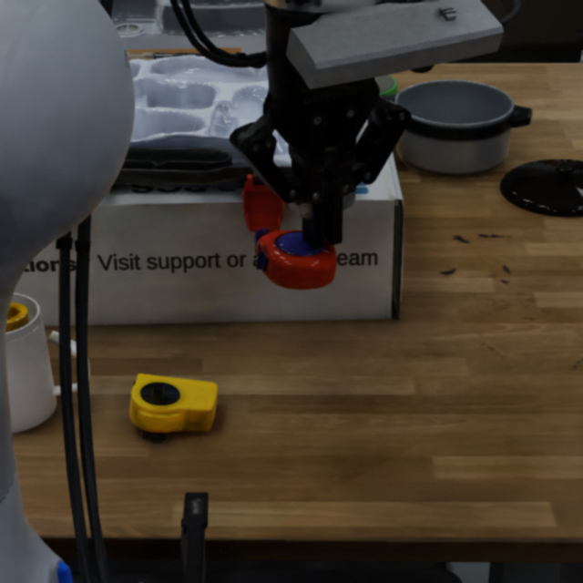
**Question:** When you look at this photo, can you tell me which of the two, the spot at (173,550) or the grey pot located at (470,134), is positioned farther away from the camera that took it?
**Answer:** the grey pot located at (470,134)

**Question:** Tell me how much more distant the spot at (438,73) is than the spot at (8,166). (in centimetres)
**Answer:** 122.2 cm

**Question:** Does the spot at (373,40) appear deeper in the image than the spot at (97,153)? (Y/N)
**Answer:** Y

